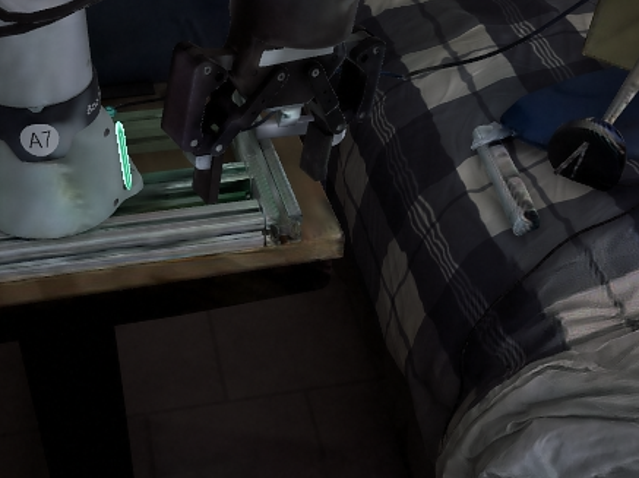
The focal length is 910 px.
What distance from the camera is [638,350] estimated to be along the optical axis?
96.3 centimetres

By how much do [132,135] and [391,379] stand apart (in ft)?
2.22

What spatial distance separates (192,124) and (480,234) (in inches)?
28.07

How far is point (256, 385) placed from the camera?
69.06 inches

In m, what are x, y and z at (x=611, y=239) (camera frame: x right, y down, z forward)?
(0.349, 0.000, 1.081)

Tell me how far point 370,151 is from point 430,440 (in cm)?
46.7

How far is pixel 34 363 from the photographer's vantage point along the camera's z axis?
39.26 inches

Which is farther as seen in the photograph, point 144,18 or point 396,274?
point 396,274

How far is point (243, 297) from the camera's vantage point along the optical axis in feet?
3.30

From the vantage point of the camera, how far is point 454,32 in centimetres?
151.5

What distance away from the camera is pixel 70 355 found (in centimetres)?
100.5

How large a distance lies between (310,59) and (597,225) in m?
0.65

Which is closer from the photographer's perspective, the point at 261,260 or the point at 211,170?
the point at 211,170

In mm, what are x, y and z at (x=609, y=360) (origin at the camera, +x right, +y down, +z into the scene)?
(312, 131, 977)

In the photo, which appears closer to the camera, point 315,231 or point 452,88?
point 315,231

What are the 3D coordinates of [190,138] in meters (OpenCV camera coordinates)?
(-0.075, -0.059, 0.532)

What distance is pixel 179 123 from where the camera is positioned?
52.9 cm

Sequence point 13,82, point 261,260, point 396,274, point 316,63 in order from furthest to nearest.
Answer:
point 396,274
point 261,260
point 13,82
point 316,63

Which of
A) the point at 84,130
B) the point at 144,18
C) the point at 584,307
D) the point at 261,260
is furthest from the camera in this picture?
the point at 144,18

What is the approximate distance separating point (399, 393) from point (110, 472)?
1.699ft

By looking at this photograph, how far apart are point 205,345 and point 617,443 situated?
107.5cm

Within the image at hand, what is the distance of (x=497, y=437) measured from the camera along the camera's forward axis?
0.98 meters

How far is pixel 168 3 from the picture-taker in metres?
1.14
